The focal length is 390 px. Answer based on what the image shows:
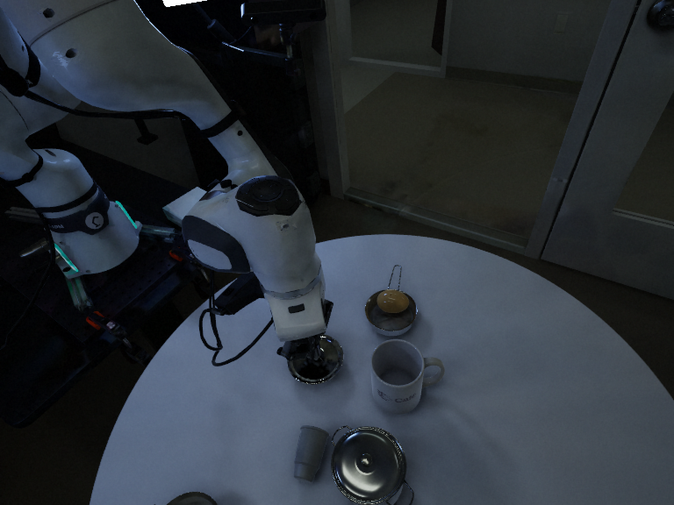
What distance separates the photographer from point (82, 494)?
4.209ft

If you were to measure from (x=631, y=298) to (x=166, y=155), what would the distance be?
2247 mm

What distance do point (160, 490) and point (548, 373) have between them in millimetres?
646

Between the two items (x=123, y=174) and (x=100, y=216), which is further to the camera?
(x=123, y=174)

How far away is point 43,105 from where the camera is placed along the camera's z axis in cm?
63.9

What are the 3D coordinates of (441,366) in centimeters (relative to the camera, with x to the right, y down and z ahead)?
(16.2, 17.6, 61.1)

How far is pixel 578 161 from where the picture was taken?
4.722 ft

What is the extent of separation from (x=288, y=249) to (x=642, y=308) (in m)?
1.718

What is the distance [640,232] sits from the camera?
1.484 meters

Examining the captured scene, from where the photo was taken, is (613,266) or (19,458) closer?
(19,458)

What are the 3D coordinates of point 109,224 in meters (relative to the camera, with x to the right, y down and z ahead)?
(-0.464, -0.056, 0.804)

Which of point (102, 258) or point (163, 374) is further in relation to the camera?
point (102, 258)

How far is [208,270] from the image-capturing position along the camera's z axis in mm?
1959

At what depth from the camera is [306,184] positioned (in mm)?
2053

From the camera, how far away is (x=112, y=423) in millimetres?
1442

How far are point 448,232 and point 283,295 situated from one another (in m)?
1.618

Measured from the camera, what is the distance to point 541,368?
26.48 inches
